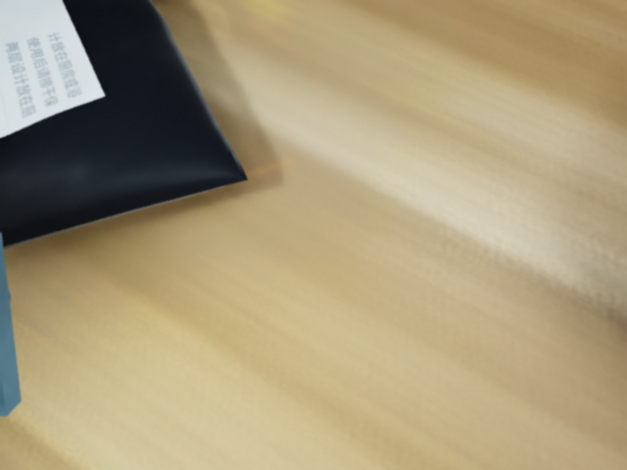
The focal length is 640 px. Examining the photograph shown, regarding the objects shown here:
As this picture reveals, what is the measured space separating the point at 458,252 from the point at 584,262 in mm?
55

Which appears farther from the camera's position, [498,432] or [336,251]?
[336,251]

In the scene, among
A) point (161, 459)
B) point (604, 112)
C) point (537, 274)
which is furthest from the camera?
point (604, 112)

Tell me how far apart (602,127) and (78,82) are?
246mm

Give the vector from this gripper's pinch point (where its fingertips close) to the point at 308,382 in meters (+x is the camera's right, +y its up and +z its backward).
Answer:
(-0.005, -0.048, -0.180)

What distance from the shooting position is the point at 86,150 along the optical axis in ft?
0.859

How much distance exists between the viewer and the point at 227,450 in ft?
0.826

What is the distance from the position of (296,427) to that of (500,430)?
0.266ft

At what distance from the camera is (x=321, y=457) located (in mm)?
250

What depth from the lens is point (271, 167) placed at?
1.010 feet

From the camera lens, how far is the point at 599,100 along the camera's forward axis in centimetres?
31.9

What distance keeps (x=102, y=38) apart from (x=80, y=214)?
0.274 ft

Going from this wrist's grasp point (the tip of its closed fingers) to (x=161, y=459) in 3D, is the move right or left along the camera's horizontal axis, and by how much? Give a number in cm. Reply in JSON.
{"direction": "left", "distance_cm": 6.3}

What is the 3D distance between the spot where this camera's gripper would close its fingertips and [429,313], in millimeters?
198

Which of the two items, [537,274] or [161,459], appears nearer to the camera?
[161,459]

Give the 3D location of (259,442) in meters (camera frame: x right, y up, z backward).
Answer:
(-0.022, -0.082, -0.253)

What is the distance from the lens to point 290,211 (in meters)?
0.297

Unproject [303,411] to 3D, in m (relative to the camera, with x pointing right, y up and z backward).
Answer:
(-0.004, -0.072, -0.257)

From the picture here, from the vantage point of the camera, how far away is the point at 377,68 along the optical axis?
332mm

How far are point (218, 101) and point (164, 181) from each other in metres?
0.074

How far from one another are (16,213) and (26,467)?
102 millimetres

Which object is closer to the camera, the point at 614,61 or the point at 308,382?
the point at 308,382

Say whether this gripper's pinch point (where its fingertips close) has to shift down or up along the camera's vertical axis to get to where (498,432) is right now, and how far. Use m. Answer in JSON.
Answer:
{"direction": "down", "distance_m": 0.066}

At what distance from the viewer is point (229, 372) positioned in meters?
0.265

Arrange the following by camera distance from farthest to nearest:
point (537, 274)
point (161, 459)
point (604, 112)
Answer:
1. point (604, 112)
2. point (537, 274)
3. point (161, 459)

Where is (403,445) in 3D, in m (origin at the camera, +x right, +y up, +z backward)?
(0.035, -0.083, -0.251)

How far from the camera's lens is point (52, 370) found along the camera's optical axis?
0.879 ft
